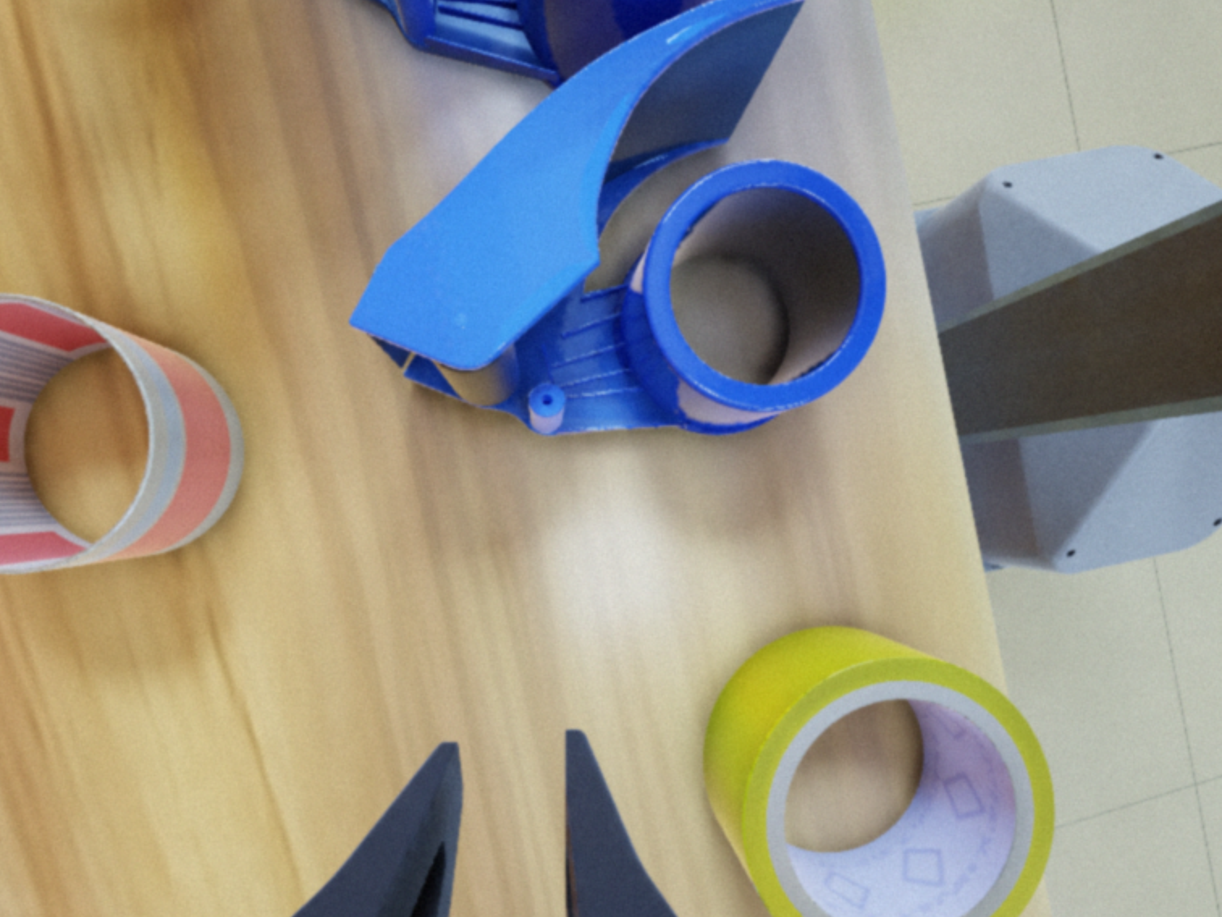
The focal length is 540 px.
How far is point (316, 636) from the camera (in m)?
0.202
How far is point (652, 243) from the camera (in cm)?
15.6
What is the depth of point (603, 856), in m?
0.062
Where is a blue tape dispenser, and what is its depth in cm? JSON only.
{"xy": [566, 371], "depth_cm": 19.8}
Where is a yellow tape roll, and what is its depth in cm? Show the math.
Position in the image: (886, 896)
Endpoints: (745, 870), (1022, 715)
Apparent size = √((1022 - 745)² + (870 - 715)²) = 317 px
Actual size ≈ 10.1 cm
Distance from the camera = focal length × actual size / apparent size = 540 × 10.1 / 317 = 17.2 cm
